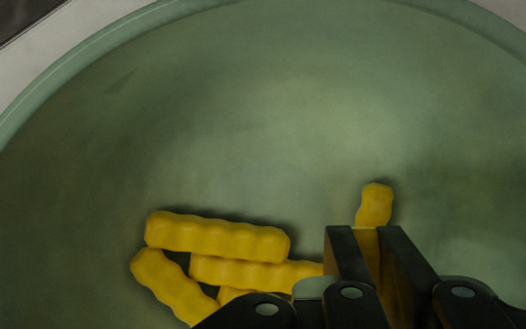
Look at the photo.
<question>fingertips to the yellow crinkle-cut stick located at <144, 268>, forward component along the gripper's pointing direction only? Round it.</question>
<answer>2 centimeters</answer>
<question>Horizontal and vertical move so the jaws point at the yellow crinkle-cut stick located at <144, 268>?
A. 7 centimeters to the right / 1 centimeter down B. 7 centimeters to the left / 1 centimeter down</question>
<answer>B. 7 centimeters to the left / 1 centimeter down</answer>
